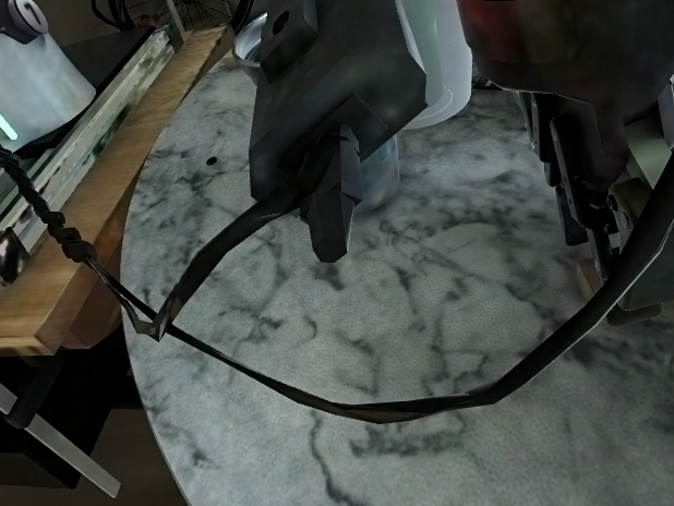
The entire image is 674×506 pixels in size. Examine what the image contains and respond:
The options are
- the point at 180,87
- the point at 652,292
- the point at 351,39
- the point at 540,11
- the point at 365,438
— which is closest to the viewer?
the point at 351,39

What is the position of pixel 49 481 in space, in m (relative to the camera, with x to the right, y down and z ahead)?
(-0.533, 0.423, 0.932)

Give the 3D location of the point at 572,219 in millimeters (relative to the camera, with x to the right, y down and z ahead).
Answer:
(116, -16, 269)

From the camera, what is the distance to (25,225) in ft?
1.589

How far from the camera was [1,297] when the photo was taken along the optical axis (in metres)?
0.447

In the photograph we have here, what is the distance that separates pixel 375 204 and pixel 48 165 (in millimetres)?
377

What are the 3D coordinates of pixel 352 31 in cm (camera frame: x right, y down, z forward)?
(0.3, -4.6, 11.0)

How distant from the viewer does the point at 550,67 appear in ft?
0.517

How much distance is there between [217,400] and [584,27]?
0.770ft

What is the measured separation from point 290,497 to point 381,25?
0.202 m

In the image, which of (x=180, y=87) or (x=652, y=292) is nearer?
(x=652, y=292)

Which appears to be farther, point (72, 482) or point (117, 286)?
point (72, 482)

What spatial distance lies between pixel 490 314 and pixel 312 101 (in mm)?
205

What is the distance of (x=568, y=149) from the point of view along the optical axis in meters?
0.190

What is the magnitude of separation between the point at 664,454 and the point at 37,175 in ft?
1.866

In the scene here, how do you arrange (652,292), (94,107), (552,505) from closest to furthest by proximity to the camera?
(652,292) → (552,505) → (94,107)

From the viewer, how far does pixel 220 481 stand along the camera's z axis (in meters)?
0.247

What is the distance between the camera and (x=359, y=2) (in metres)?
0.122

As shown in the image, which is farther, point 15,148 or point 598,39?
point 15,148

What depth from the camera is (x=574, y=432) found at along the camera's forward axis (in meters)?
0.228

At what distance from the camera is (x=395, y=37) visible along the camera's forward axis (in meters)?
0.107

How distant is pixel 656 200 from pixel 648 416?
17.5 cm

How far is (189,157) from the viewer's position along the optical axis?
0.488 meters
